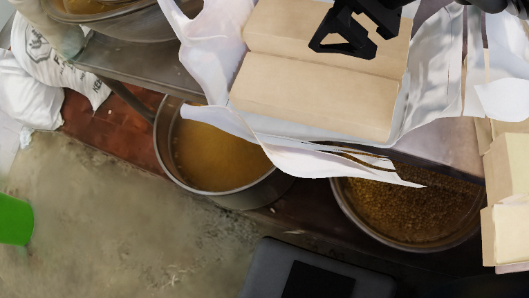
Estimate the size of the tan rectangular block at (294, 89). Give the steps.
Physical size ~ 21.8 cm
Endpoints: (236, 76), (393, 112)
Size in pixels = sqrt((393 - 236)**2 + (112 - 76)**2) = 161 px
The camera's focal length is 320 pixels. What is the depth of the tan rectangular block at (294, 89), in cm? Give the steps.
Distance from the camera = focal length * physical size / size in pixels = 320 * 21.8 / 161 = 43.3 cm
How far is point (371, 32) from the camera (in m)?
0.396
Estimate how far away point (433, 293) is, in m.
0.839
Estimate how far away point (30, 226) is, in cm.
121.7
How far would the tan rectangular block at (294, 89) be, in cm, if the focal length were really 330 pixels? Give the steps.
Distance from the camera = focal length * physical size / size in pixels = 330 * 21.8 / 161 = 44.7 cm
